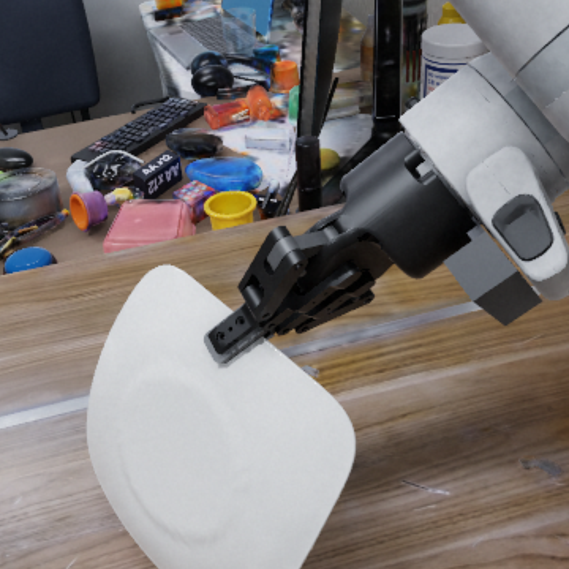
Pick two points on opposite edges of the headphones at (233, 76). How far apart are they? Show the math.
Actual size ≈ 18.3 cm
Edges: (191, 72), (270, 80)
Size in pixels = sqrt((270 - 191)^2 + (80 - 72)^2) = 79 px
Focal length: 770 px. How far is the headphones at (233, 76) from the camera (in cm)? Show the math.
Depth = focal length * actual size / size in pixels = 770 * 18.3 / 79 = 178.4 cm
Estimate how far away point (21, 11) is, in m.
2.008
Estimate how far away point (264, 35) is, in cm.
200.5
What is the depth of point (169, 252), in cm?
98.4
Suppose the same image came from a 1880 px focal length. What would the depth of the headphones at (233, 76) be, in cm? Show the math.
Depth = focal length * actual size / size in pixels = 1880 * 18.3 / 79 = 435.5 cm
